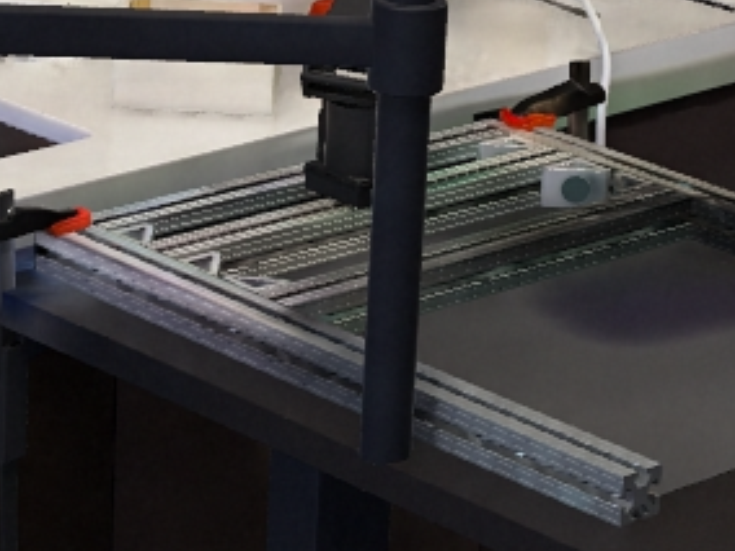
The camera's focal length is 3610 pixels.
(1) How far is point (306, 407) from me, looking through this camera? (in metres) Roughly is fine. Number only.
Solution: 2.5
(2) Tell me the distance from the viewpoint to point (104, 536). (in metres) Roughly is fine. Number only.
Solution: 2.9
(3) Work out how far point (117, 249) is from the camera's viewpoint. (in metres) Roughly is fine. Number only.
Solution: 2.7
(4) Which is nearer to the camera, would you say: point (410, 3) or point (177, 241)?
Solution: point (410, 3)
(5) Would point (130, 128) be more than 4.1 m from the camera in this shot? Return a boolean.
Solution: false
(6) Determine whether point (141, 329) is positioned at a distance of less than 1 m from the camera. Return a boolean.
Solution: false
